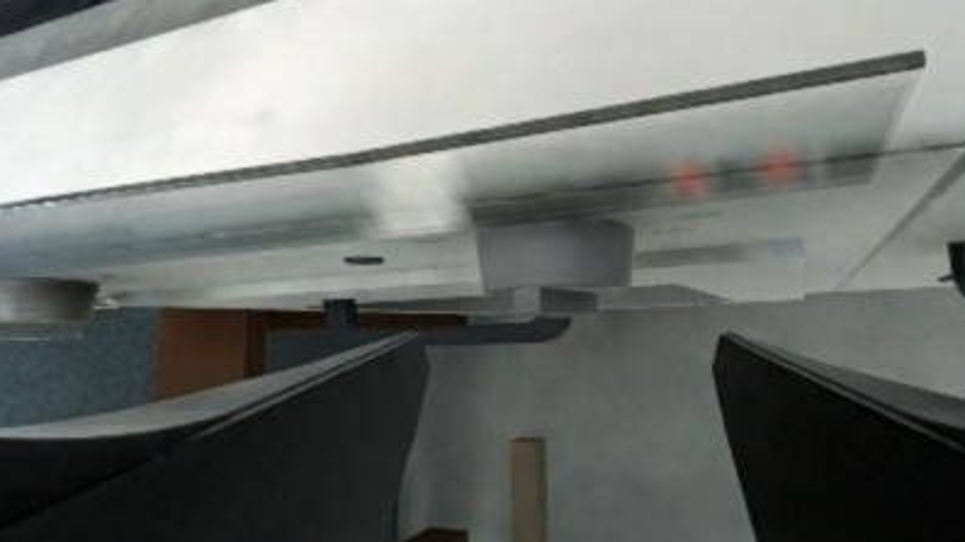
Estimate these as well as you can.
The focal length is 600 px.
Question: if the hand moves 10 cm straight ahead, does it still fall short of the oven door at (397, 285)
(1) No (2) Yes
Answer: 1

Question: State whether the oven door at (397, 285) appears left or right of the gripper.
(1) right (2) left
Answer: 2

